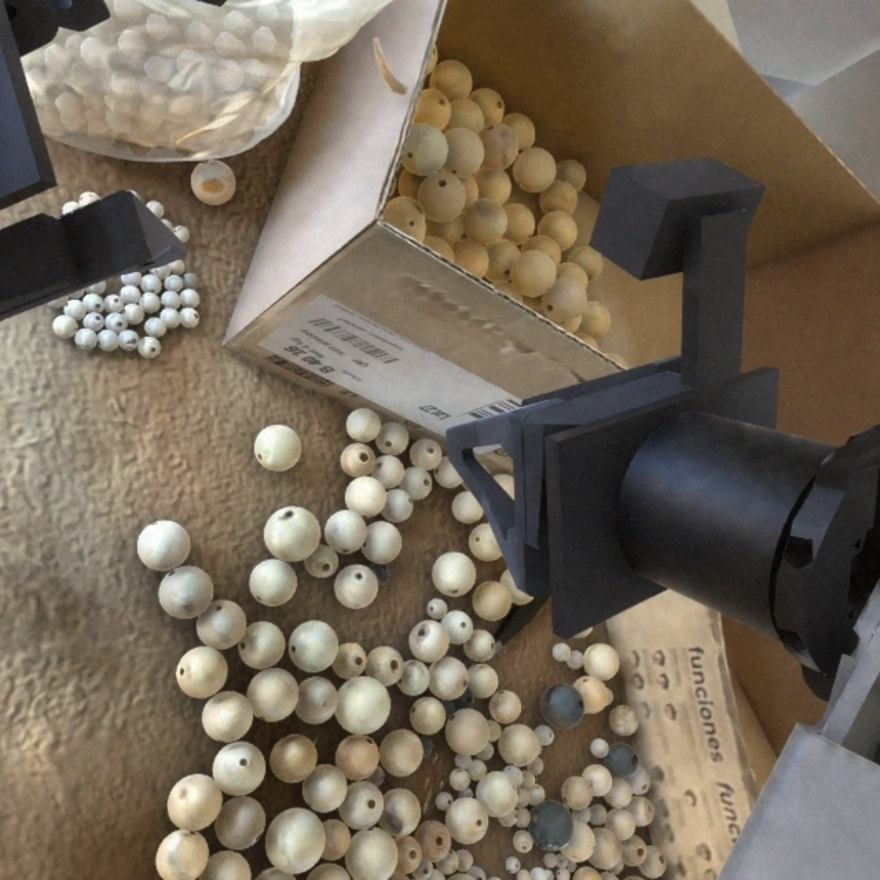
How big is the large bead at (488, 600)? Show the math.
Real size ≈ 2.4 cm
Opposite edges: (471, 600), (511, 600)
Size in pixels = 511 - 471 = 40 px
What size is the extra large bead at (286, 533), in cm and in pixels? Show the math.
Real size ≈ 2.9 cm
Opposite edges: (264, 533), (320, 533)
Size in pixels = 320 - 264 = 56 px
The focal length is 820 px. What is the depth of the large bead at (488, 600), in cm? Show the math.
Depth = focal length · real size / size in pixels = 820 · 2.4 / 40 = 49.2 cm
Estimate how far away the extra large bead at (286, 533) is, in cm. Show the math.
Depth = focal length · real size / size in pixels = 820 · 2.9 / 56 = 42.5 cm
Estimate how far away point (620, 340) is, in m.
0.640
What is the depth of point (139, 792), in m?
0.386
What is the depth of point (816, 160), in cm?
55.9
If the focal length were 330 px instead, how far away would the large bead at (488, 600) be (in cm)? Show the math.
Depth = focal length · real size / size in pixels = 330 · 2.4 / 40 = 19.8 cm
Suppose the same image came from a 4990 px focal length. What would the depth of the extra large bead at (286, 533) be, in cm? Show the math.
Depth = focal length · real size / size in pixels = 4990 · 2.9 / 56 = 258.4 cm
